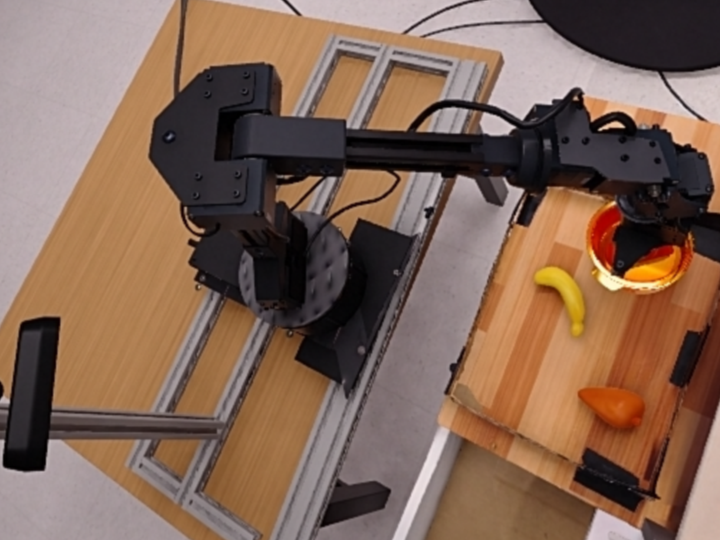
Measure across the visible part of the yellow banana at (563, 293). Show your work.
Real size ≈ 5.9 cm
Edge pixels: (546, 268), (581, 320)
Apparent size = √((581 − 546)² + (320 − 268)²) = 63 px
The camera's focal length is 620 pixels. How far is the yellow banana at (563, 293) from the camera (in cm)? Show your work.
Depth = focal length × real size ÷ apparent size = 620 × 5.9 ÷ 63 = 58.1 cm
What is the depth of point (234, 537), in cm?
66.7
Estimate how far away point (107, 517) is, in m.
1.324
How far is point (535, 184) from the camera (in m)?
0.384
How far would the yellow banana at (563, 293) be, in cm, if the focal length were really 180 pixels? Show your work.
Depth = focal length × real size ÷ apparent size = 180 × 5.9 ÷ 63 = 16.9 cm
